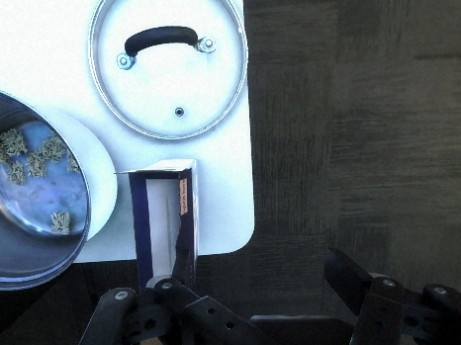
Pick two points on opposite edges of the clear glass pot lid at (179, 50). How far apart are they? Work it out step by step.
Physical span ≈ 16.7 cm
Edge pixels: (88, 50), (248, 50)
Span in pixels = 248 - 88 = 160 px
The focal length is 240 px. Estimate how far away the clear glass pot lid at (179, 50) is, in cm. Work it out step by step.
Depth = focal length × physical span / span in pixels = 240 × 16.7 / 160 = 25.1 cm
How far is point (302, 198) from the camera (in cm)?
95.1
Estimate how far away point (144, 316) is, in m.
0.10
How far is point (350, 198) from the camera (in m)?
0.95
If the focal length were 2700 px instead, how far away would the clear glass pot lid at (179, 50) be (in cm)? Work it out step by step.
Depth = focal length × physical span / span in pixels = 2700 × 16.7 / 160 = 281.8 cm
